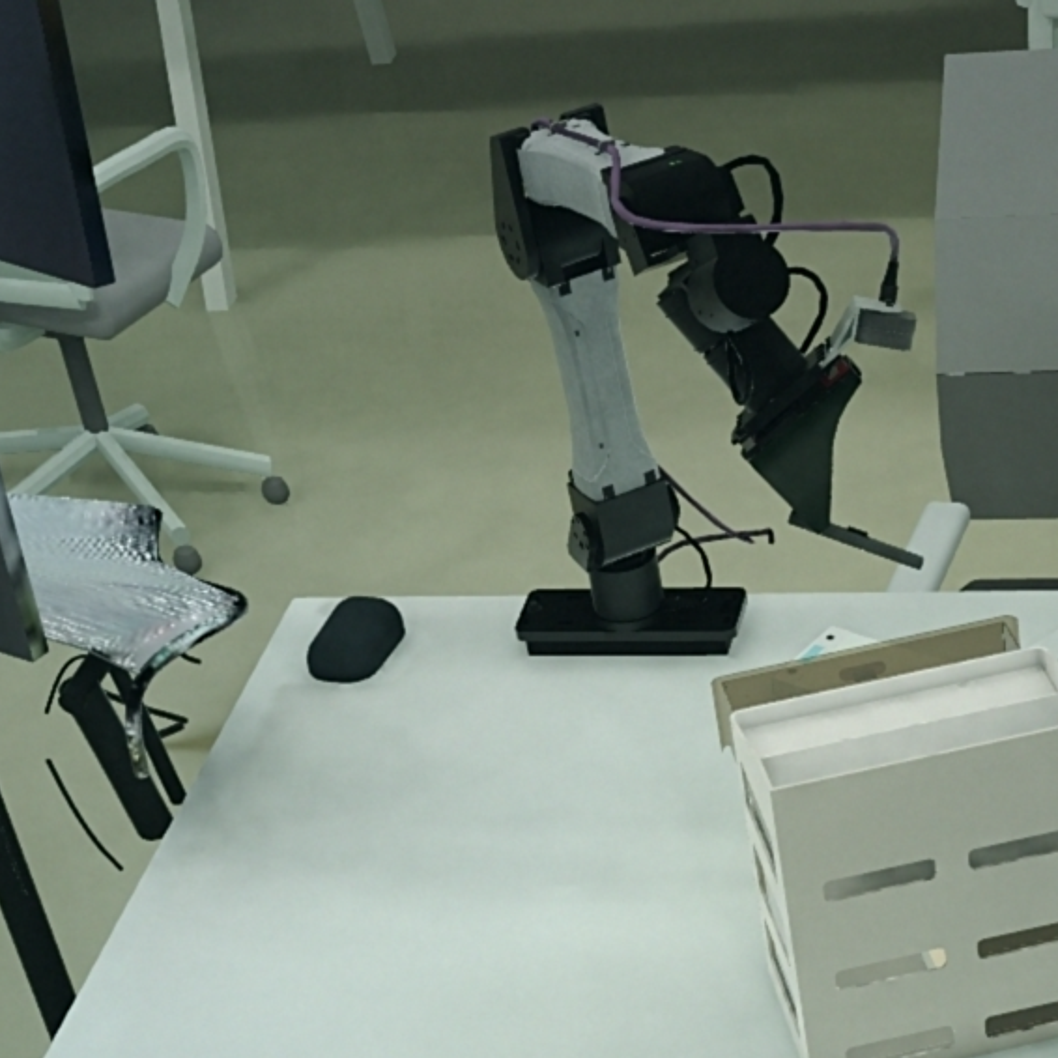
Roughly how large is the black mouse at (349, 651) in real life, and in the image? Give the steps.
Real size ≈ 9.4 cm
Opposite edges: (328, 682), (385, 599)
Apparent size = √((385 - 328)² + (682 - 599)²) = 101 px
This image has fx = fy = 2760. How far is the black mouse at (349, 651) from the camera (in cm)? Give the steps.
Distance = focal length × real size / apparent size = 2760 × 9.4 / 101 = 256.9 cm
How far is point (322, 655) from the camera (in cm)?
244.6
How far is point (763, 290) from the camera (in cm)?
190.5
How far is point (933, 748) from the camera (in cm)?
186.1
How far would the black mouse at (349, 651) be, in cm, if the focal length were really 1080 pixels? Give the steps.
Distance = focal length × real size / apparent size = 1080 × 9.4 / 101 = 100.5 cm
